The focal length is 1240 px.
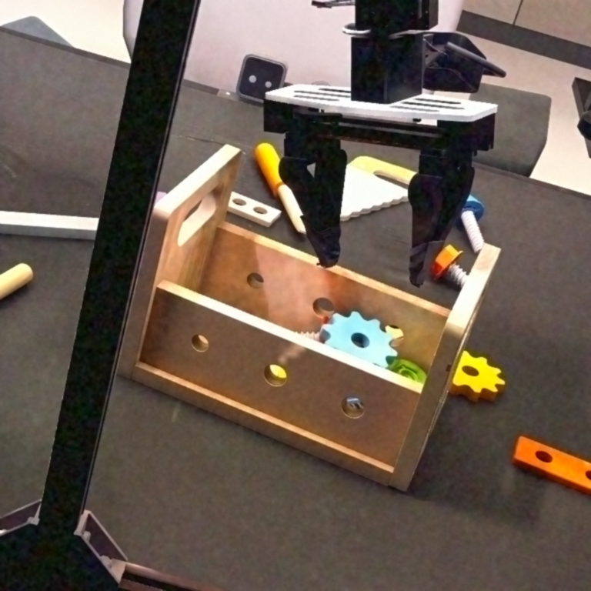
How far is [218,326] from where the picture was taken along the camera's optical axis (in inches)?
30.97

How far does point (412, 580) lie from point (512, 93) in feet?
3.544

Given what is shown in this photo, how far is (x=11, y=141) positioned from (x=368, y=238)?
322 mm

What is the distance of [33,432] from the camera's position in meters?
0.748

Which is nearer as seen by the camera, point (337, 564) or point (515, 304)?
point (337, 564)

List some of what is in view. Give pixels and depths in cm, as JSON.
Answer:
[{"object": "toolbox", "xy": [173, 322], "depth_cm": 79.6}]

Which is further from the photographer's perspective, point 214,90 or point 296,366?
point 214,90

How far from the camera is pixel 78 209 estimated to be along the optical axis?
3.281 feet

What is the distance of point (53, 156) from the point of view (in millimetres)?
1070

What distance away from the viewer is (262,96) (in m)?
1.280

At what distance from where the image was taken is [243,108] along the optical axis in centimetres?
127.1

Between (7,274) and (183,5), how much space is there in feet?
1.380

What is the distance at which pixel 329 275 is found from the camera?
0.867 metres

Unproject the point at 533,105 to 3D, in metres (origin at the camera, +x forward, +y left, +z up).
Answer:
(1.660, -0.319, 0.255)

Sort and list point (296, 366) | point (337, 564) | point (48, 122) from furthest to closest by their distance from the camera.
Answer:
point (48, 122), point (296, 366), point (337, 564)

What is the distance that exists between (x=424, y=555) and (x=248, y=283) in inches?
9.75

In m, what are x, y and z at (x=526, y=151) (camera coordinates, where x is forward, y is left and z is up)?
(1.502, -0.281, 0.174)

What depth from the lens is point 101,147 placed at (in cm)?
110.9
